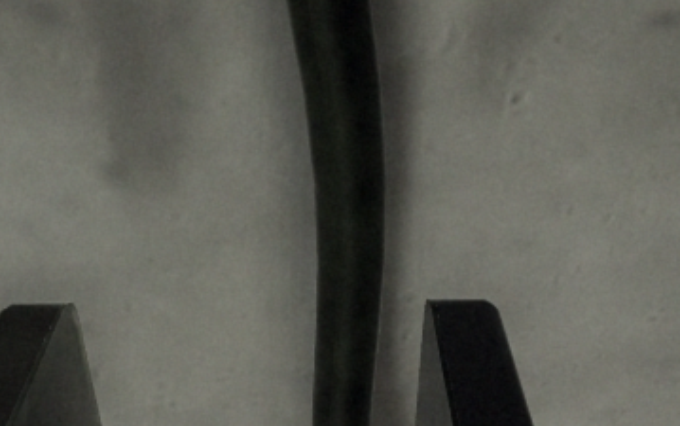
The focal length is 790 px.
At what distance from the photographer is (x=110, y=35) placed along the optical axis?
0.288 ft

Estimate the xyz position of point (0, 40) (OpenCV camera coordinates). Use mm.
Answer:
(-37, -19, 85)

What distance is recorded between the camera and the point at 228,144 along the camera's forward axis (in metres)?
0.099

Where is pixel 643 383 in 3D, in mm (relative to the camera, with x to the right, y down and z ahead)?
(57, 32, 150)

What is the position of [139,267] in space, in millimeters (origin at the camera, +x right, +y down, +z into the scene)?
(-27, 7, 105)

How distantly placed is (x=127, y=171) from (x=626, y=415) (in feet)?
0.360

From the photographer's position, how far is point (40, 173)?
9.4cm

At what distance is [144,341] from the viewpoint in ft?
0.365

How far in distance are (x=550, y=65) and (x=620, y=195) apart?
0.028 m

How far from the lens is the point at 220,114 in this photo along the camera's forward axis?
3.80 inches

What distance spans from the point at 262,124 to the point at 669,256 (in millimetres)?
76

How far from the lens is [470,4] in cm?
9.9

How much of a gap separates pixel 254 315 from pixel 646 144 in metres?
0.064

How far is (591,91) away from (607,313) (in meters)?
0.044

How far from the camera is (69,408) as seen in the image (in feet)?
0.243

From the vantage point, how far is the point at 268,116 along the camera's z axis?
99 mm

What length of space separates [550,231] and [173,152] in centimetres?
6.0

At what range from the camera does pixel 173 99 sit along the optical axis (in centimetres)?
9.4
